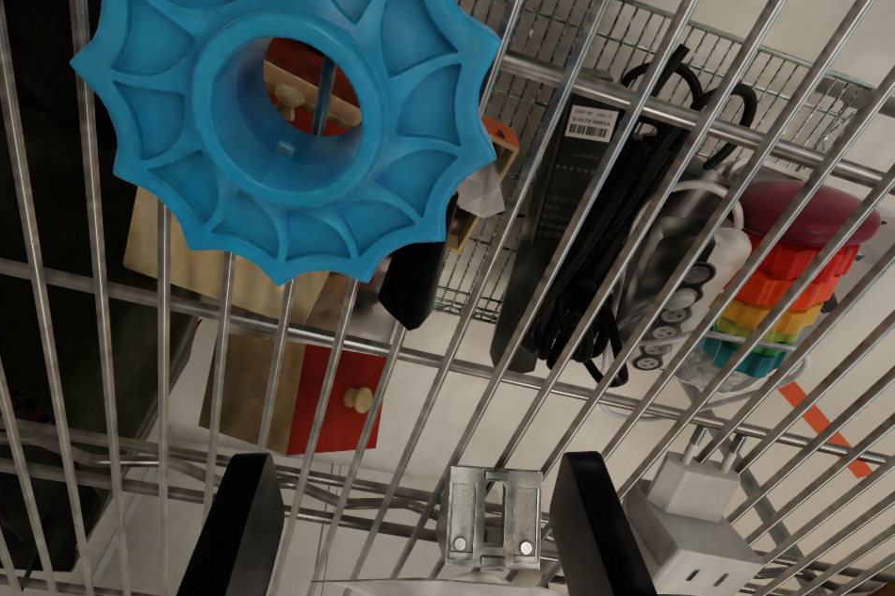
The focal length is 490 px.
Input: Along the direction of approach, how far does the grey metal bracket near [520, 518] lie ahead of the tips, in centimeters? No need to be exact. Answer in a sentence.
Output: The grey metal bracket near [520, 518] lies ahead of the gripper tips, along the gripper axis, by 5 cm.
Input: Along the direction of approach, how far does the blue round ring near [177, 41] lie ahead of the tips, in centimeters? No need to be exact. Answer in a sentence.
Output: The blue round ring near [177, 41] lies ahead of the gripper tips, along the gripper axis, by 3 cm.
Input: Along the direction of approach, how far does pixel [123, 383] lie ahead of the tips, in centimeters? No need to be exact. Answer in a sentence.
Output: Pixel [123, 383] lies ahead of the gripper tips, along the gripper axis, by 22 cm.
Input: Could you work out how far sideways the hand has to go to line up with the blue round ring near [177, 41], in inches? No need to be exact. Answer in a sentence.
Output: To be in line with the blue round ring near [177, 41], the fingertips should slide 2 in to the left.
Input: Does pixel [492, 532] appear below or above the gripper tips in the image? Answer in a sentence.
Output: Pixel [492, 532] appears below the gripper tips in the image.
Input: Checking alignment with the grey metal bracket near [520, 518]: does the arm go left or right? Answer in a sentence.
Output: The lateral correction needed for the grey metal bracket near [520, 518] is to the right.
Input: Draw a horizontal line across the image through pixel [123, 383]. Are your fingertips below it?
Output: Yes.
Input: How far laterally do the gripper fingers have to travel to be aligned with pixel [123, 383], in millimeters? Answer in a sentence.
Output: Measured left/right from the fingertips, pixel [123, 383] sits 232 mm to the left.
